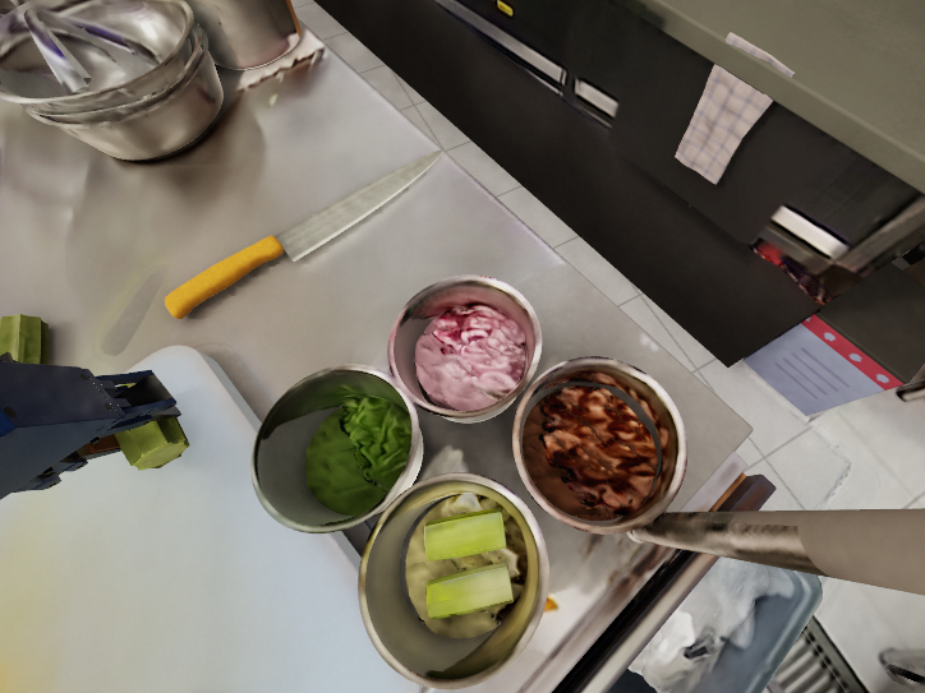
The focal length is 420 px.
**Question:** Quick check: width of the steel container @ (x=437, y=671), in inches? Roughly is fine. Just the number.
**Answer:** 5

**Question:** Range to the knife @ (x=297, y=238), in inches? Roughly is fine. Just the number.
**Answer:** 19

**Question:** Who is nearer to the camera, the green gourd segment @ (x=162, y=447) or the steel container @ (x=437, y=671)?
**Answer:** steel container

